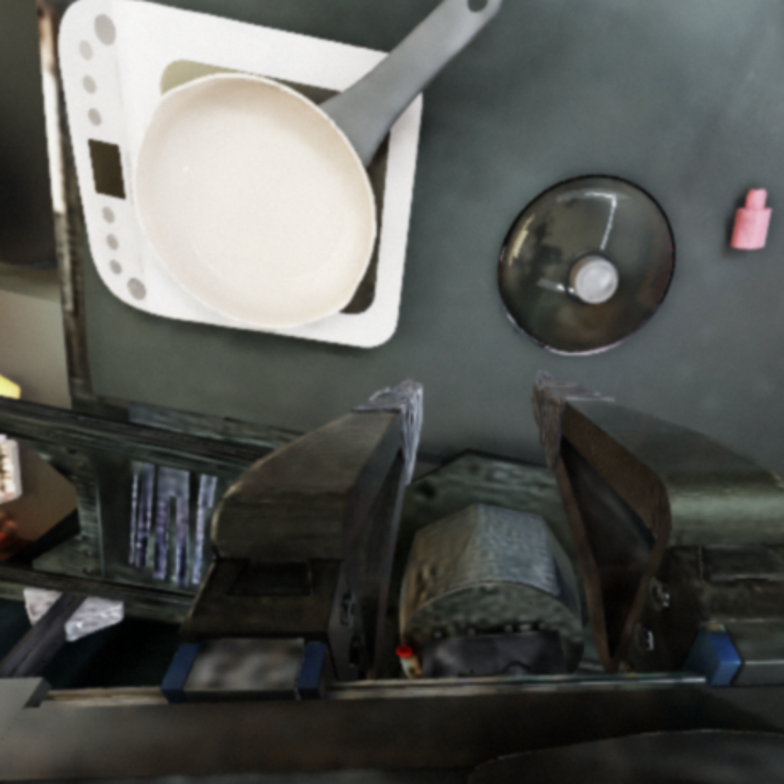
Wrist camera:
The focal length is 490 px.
camera range to the toy frying pan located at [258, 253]	27.6 centimetres
left or right from the fingertips to the toy frying pan	left
lateral correction for pixel [557, 207]	right by 5.6 centimetres
